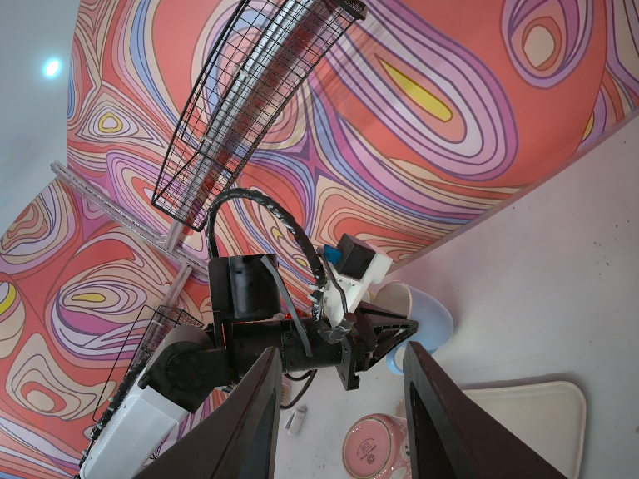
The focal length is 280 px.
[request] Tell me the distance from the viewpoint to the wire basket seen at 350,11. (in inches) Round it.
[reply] 6 inches
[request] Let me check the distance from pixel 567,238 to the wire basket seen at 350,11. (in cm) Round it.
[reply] 37 centimeters
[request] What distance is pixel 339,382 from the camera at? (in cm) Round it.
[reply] 53 centimeters
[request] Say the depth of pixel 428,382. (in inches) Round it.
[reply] 3 inches
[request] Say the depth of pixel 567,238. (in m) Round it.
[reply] 0.28 meters
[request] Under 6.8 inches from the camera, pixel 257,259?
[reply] no
